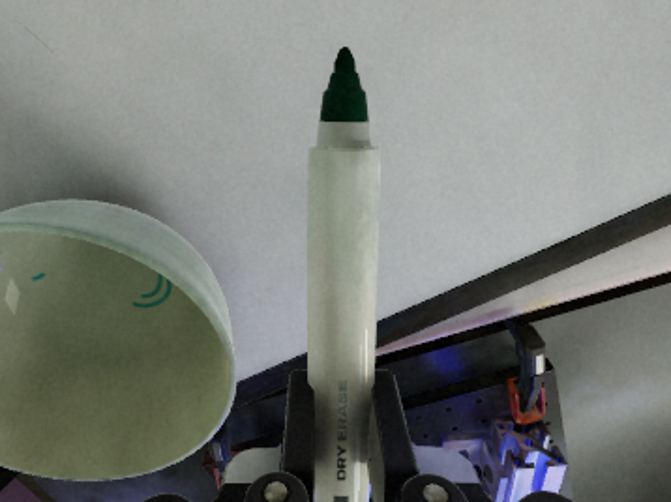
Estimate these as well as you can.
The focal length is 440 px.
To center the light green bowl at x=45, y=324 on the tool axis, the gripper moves 16.1 cm to the left and 4.0 cm down.
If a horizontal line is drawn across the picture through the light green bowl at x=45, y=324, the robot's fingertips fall below it.
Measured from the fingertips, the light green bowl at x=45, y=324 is 20.6 cm away.
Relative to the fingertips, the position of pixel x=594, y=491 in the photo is lower.
